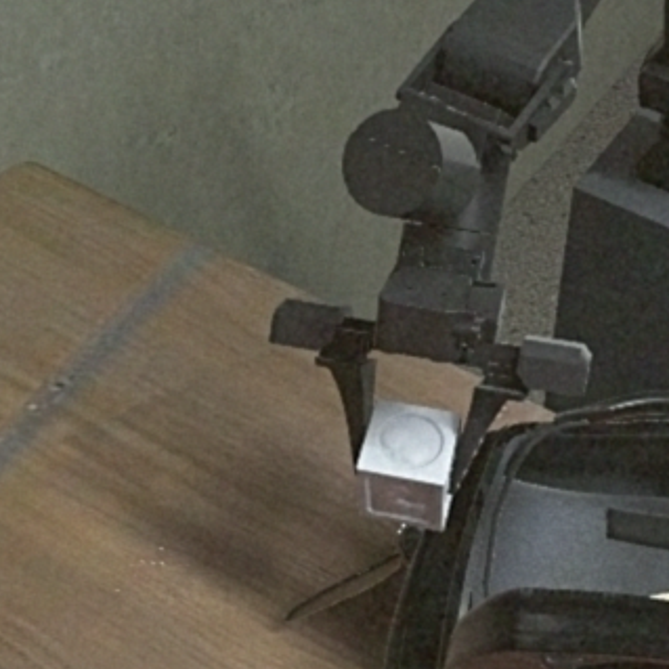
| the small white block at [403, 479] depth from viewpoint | 84.2 centimetres |
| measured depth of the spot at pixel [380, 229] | 209.9 centimetres |
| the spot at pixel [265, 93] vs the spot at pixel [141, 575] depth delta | 63.5 centimetres |
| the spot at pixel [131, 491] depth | 108.0 centimetres |
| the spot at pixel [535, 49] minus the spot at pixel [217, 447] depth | -29.2 centimetres |
